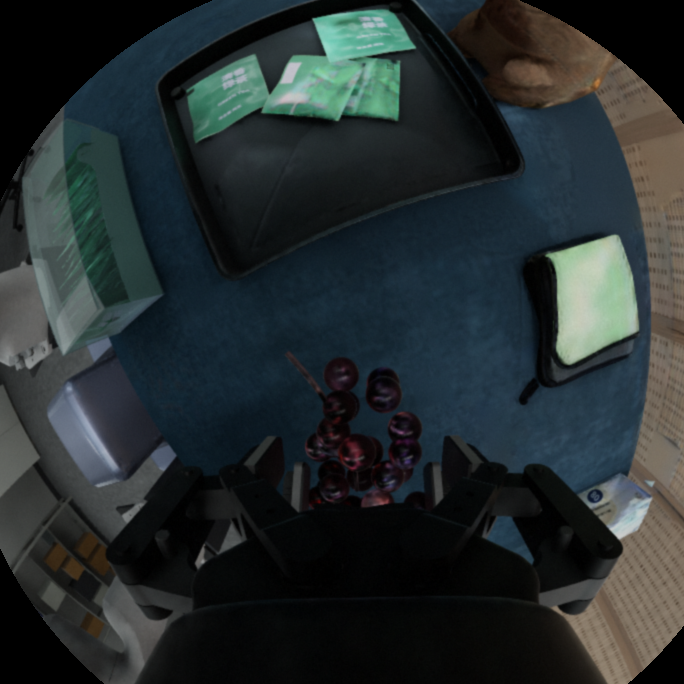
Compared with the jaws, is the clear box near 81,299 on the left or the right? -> left
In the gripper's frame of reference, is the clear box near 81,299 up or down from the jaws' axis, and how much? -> up 103 mm
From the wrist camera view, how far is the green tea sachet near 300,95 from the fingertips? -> 294 mm
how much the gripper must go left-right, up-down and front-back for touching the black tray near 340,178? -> left 19 mm, up 197 mm, forward 78 mm
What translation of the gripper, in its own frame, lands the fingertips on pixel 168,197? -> left 199 mm, up 213 mm, forward 82 mm
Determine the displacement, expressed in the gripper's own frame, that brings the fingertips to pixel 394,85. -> right 28 mm, up 297 mm, forward 50 mm
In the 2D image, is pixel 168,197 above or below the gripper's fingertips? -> above
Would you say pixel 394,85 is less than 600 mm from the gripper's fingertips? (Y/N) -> Y
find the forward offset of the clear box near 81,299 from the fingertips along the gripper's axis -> 9 mm
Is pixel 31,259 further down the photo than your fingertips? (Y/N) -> N
